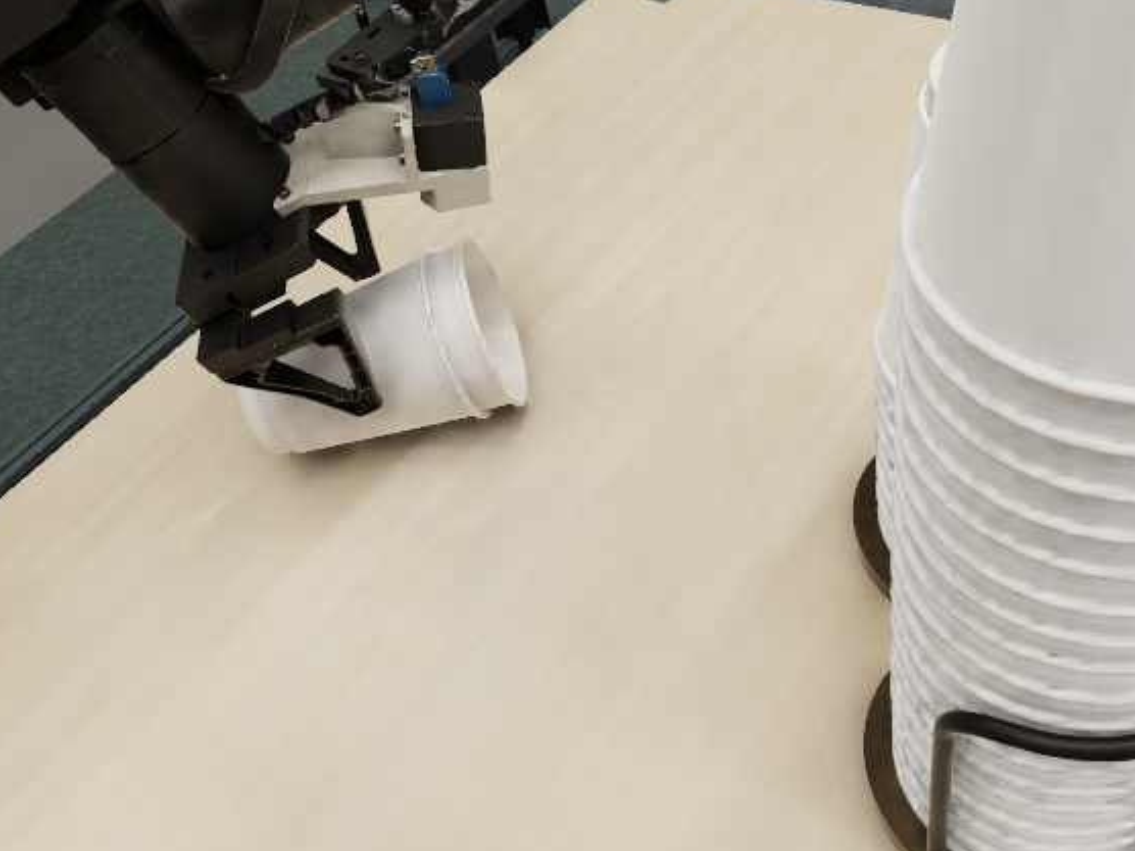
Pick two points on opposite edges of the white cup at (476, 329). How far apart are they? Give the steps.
Real span ≈ 8.1 cm
Endpoints: (449, 247), (502, 405)
Span in the image = √((502 − 449)² + (405 − 247)²) = 167 px
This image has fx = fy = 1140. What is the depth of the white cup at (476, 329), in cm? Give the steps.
Distance = focal length × real span / span in the image = 1140 × 8.1 / 167 = 55.3 cm
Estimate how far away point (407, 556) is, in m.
0.535
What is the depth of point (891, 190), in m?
0.629
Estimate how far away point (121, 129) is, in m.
0.438
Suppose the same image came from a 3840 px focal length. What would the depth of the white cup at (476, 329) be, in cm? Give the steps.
Distance = focal length × real span / span in the image = 3840 × 8.1 / 167 = 186.3 cm
